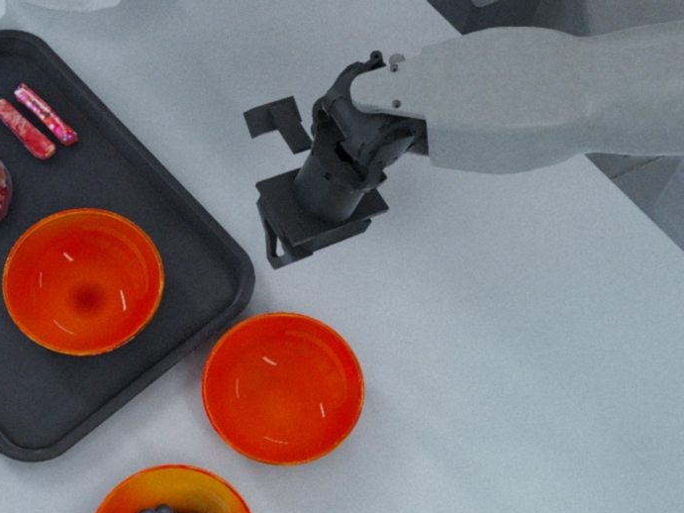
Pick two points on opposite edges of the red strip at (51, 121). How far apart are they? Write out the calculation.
Actual size: about 8.5 cm
Endpoints: (17, 88), (74, 142)
Size in pixels = sqrt((74 - 17)^2 + (142 - 88)^2) = 79 px
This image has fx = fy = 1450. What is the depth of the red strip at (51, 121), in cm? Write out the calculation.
Depth = focal length * actual size / size in pixels = 1450 * 8.5 / 79 = 156.0 cm
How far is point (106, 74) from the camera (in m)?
1.554
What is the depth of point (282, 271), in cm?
147.2
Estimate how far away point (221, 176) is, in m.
1.512
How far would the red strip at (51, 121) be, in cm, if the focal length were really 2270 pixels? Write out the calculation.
Depth = focal length * actual size / size in pixels = 2270 * 8.5 / 79 = 244.2 cm
